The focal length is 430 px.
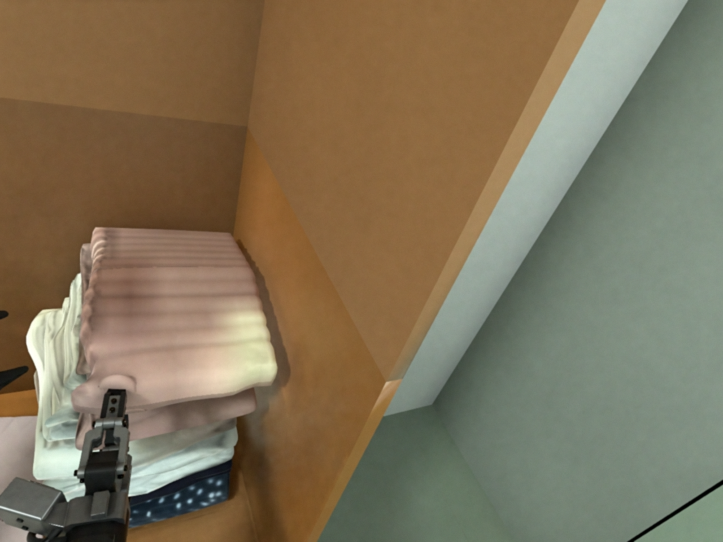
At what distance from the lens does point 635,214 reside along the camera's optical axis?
1121 millimetres

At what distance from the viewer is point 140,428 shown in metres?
0.593

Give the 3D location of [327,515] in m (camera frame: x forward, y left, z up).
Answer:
(0.548, 0.043, -0.310)

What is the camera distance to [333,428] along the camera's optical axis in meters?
0.488

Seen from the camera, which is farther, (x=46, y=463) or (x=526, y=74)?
(x=46, y=463)

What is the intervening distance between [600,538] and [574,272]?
2.508 feet

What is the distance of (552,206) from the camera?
1.308 metres

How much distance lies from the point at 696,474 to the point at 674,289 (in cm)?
44.0

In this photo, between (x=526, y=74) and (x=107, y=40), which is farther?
(x=107, y=40)

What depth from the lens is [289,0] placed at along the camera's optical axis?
1.797ft

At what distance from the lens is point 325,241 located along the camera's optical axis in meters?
0.486

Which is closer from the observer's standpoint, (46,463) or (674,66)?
(46,463)

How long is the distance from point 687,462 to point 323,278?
1.090m

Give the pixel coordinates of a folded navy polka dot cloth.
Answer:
(202,493)

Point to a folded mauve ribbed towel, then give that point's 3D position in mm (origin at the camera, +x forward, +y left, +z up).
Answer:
[189, 306], at (567, 225, -47)

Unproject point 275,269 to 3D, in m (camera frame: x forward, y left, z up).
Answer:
(0.646, 0.128, 0.002)

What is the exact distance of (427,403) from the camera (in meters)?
1.881

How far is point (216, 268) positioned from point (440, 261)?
41.8 centimetres

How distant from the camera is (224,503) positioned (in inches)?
33.34
